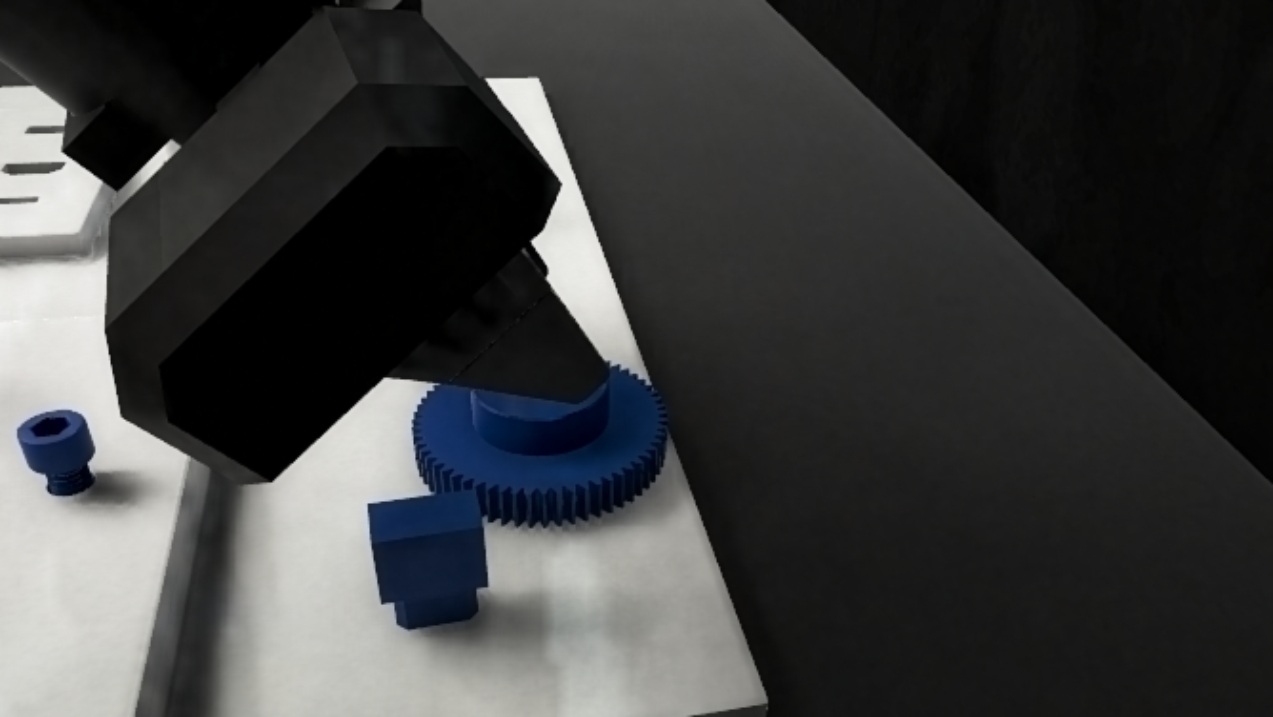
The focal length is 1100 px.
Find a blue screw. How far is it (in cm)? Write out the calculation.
Location: (50, 439)
Opposite edges: (46, 411), (73, 495)
Apparent size = √((73 − 46)² + (495 − 411)²) = 88 px
True size ≈ 1.8 cm
Distance from the camera = focal length × true size ÷ apparent size = 1100 × 1.8 ÷ 88 = 22.5 cm
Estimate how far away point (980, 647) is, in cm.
24.1
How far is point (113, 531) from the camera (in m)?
0.224
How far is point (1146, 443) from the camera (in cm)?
30.9
